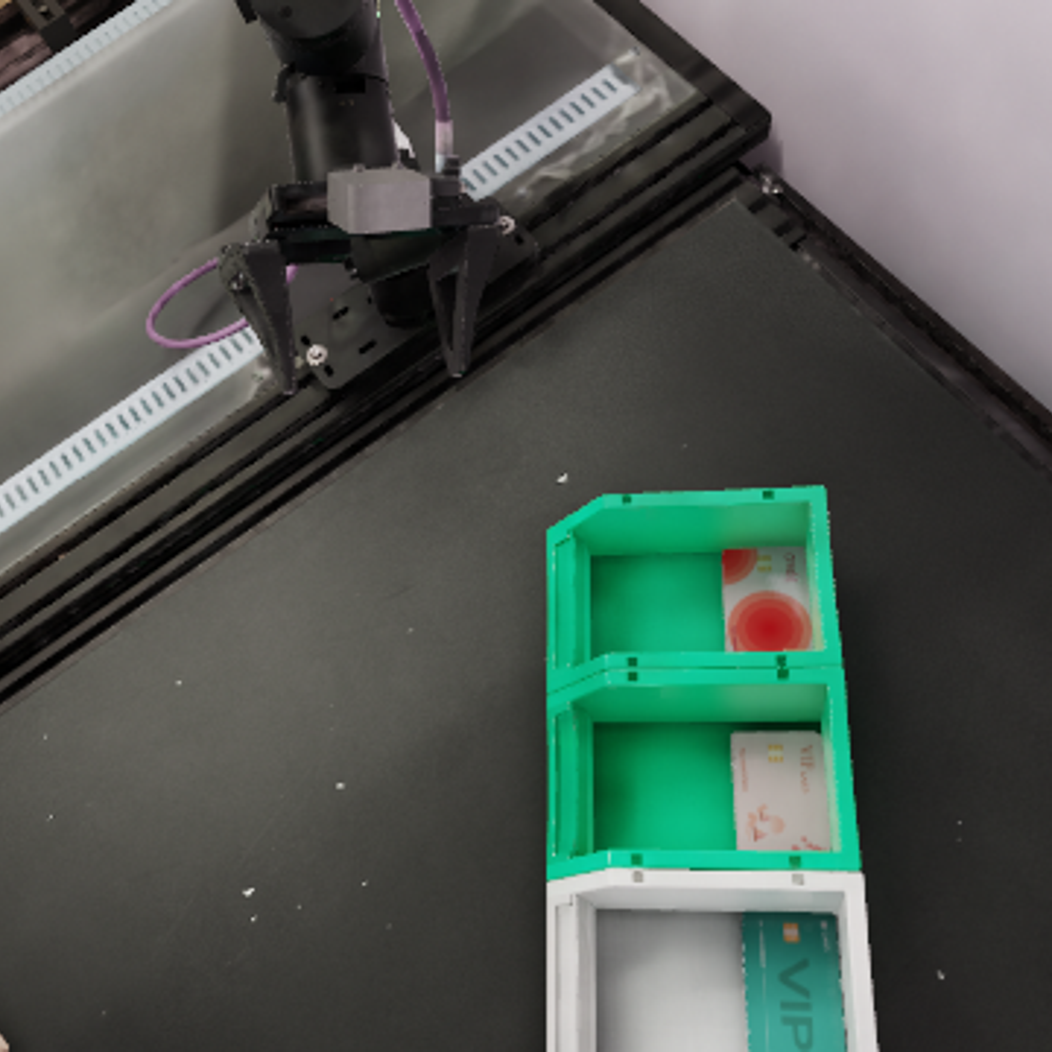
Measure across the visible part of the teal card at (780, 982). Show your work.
Actual span ≈ 5.5 cm
Edges: (745, 984), (840, 979)
Span in the image = sqrt((840 - 745)^2 + (984 - 979)^2) = 95 px
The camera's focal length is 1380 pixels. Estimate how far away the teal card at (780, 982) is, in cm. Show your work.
Depth = focal length * actual span / span in the image = 1380 * 5.5 / 95 = 79.9 cm
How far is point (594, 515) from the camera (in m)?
0.913
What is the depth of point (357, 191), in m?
0.639
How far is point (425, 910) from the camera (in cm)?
90.0
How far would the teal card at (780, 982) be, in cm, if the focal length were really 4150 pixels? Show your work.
Depth = focal length * actual span / span in the image = 4150 * 5.5 / 95 = 240.3 cm
